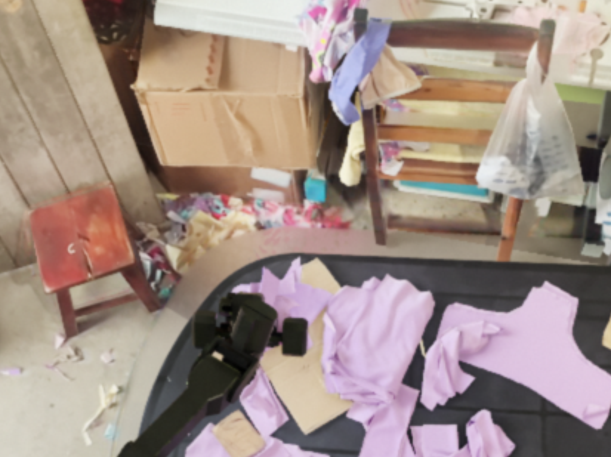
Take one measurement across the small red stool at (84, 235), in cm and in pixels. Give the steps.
Actual size ≈ 27.9 cm
Endpoints: (72, 196), (107, 308)
Size in pixels = sqrt((107 - 72)^2 + (308 - 196)^2) = 117 px
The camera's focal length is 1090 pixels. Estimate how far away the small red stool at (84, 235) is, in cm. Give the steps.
Depth = focal length * actual size / size in pixels = 1090 * 27.9 / 117 = 259.9 cm
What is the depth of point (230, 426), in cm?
179.3
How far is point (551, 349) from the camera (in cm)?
183.6
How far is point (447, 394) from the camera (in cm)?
180.9
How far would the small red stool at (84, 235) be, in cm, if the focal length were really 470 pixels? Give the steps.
Depth = focal length * actual size / size in pixels = 470 * 27.9 / 117 = 112.1 cm
